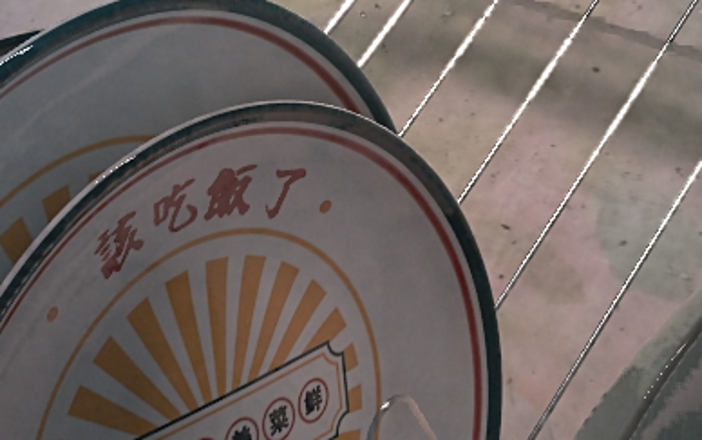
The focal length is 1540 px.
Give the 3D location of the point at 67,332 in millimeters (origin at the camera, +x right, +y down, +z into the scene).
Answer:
(-58, 23, 315)

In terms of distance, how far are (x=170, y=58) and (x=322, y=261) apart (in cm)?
6.6

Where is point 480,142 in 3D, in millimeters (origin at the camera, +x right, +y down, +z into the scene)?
(44, -26, 518)

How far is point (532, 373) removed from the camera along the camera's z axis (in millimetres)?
465

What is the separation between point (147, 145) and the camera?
30.7 centimetres

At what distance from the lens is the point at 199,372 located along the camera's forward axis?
34.7 cm

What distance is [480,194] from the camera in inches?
19.92

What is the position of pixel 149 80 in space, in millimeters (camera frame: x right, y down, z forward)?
(-44, -30, 336)

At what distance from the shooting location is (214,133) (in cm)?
32.2

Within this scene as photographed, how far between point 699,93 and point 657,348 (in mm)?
299

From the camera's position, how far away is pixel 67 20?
0.979 ft

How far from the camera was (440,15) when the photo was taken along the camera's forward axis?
554mm

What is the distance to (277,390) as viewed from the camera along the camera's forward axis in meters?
0.367

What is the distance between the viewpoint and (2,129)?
30.4cm

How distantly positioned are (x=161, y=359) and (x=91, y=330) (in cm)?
2.2
